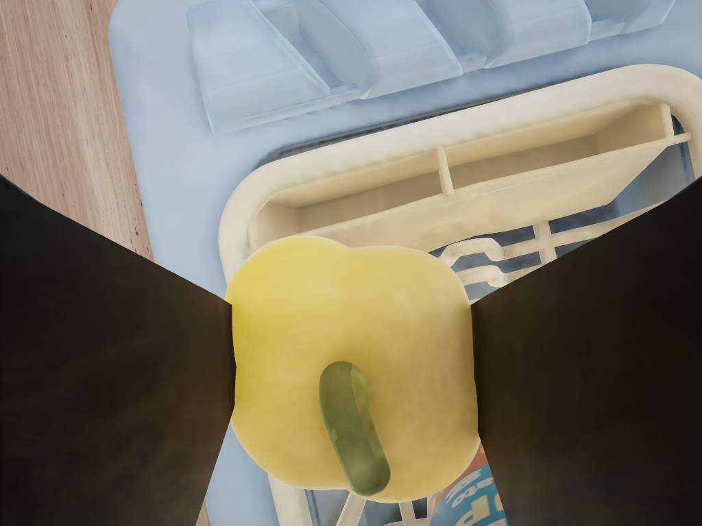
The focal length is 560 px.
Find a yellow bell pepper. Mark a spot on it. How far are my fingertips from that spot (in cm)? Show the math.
Where the fingertips would meet: at (346, 331), depth ≈ 10.6 cm
Yellow bell pepper: at (378, 401), depth ≈ 9.0 cm
Forward = object depth − fingertip depth = 9.0 − 10.6 = -1.6 cm
Right of the fingertips ≈ 0.5 cm
Down from the fingertips ≈ 0.9 cm
Total distance = √(forward² + right² + down²) = √((-1.6)² + 0.5² + 0.9²) = 1.9 cm
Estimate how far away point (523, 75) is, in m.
0.14
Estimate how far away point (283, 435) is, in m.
0.10
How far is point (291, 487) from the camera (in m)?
0.15
